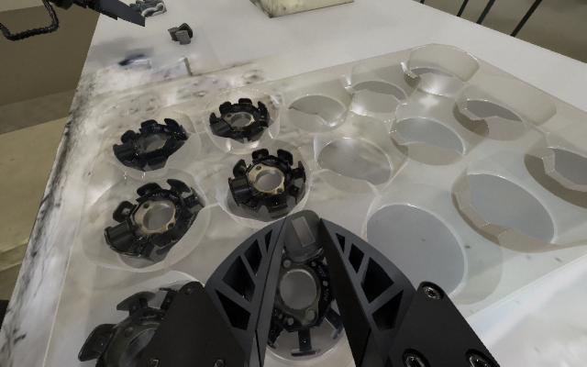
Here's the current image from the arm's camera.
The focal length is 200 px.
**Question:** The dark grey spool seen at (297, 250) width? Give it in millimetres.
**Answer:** Approximately 23 millimetres

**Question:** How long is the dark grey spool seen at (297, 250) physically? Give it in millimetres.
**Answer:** Approximately 33 millimetres

